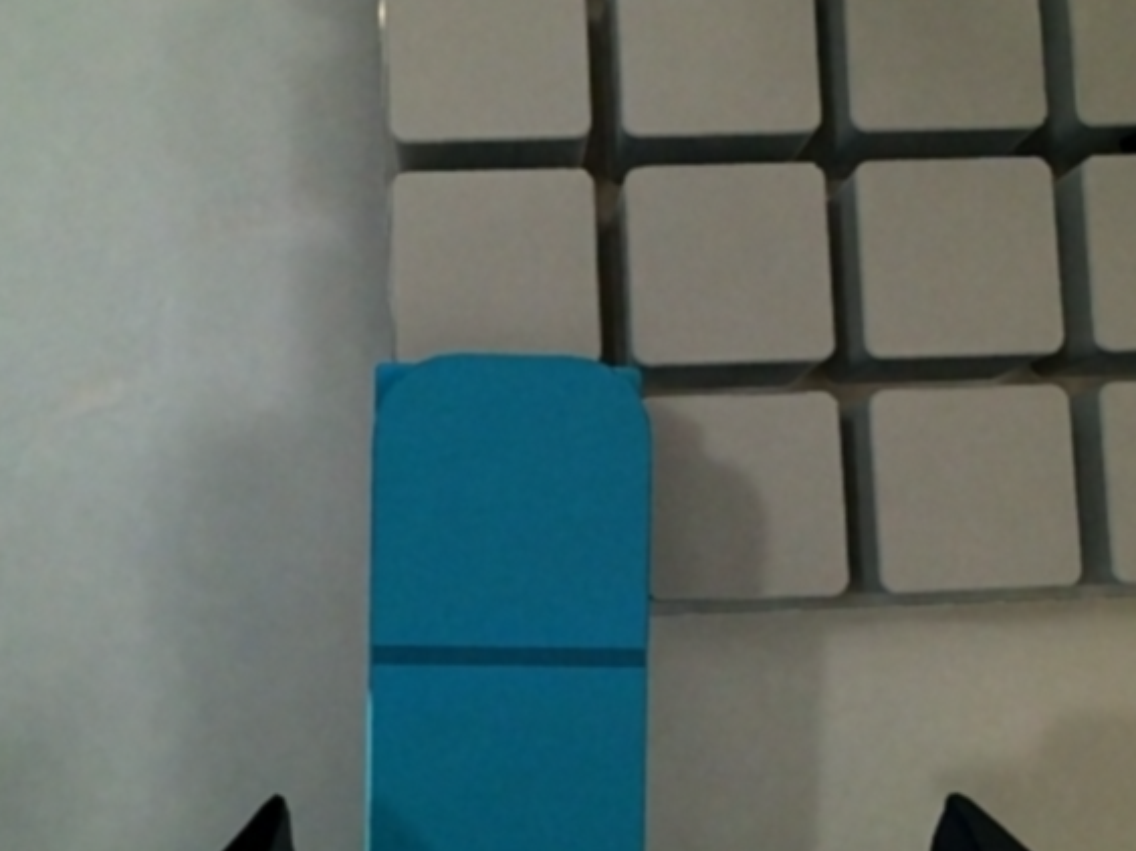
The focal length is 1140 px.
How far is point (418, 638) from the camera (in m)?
0.112
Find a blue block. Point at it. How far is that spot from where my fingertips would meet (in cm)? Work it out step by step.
Where the fingertips would meet: at (613, 836), depth ≈ 10.3 cm
Blue block: at (471, 791), depth ≈ 11.3 cm
Ahead = object depth - fingertip depth = 11.3 - 10.3 = 1.0 cm
Right of the fingertips ≈ -1.3 cm
Down from the fingertips ≈ -0.2 cm
Distance = √(ahead² + right² + down²) = √(1.0² + (-1.3)² + (-0.2)²) = 1.7 cm
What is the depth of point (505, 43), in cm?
15.7
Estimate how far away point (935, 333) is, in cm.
15.6
